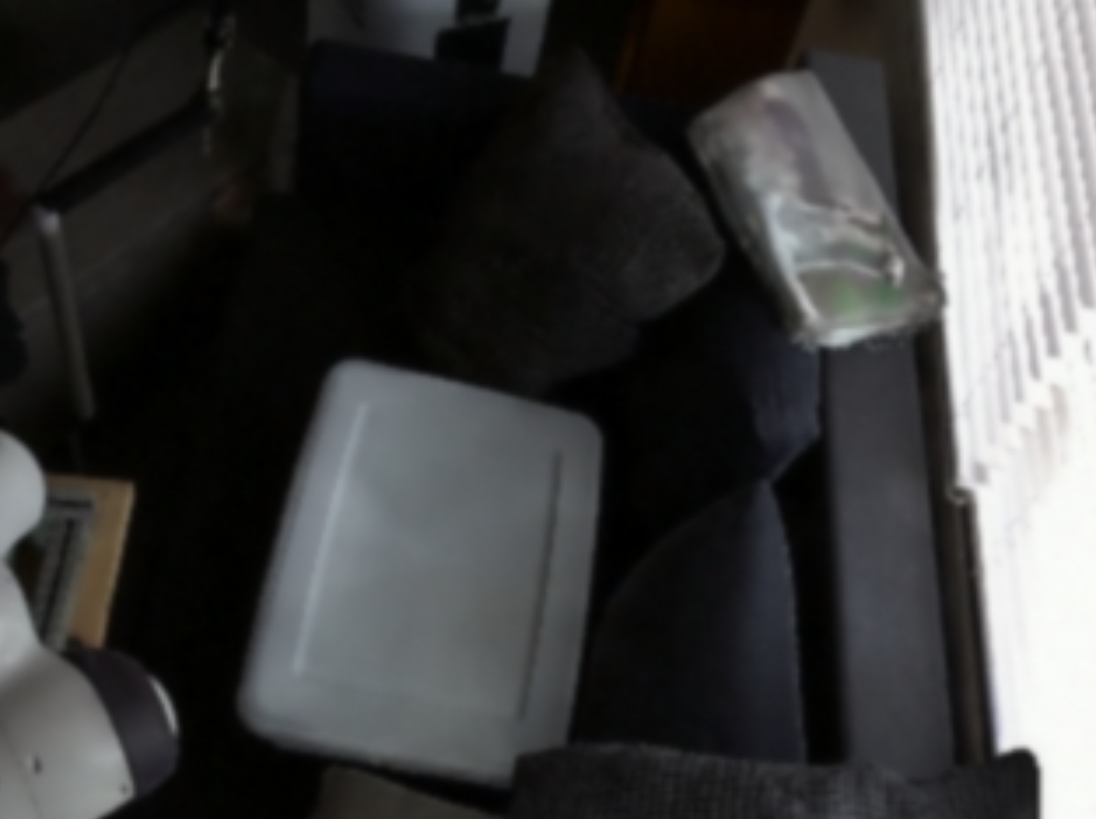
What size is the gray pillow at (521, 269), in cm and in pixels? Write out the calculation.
Actual span ~ 47.5 cm
Edge pixels: (427, 360), (654, 143)
Apparent span = sqrt((654 - 427)**2 + (360 - 143)**2) = 314 px
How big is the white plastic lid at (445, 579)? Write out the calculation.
Actual span ~ 42.5 cm
Edge pixels: (273, 541), (587, 611)
Apparent span = sqrt((587 - 273)**2 + (611 - 541)**2) = 322 px
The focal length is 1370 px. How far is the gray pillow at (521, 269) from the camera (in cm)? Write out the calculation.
Distance = focal length * actual span / apparent span = 1370 * 47.5 / 314 = 207.2 cm
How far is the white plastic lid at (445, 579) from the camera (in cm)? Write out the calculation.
Distance = focal length * actual span / apparent span = 1370 * 42.5 / 322 = 180.8 cm
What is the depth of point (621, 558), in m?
2.04
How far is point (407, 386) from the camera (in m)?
1.96
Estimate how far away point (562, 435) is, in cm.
197.3
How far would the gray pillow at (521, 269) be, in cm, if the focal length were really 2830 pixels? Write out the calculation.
Distance = focal length * actual span / apparent span = 2830 * 47.5 / 314 = 428.1 cm
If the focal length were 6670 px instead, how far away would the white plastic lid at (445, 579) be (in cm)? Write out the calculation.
Distance = focal length * actual span / apparent span = 6670 * 42.5 / 322 = 880.4 cm
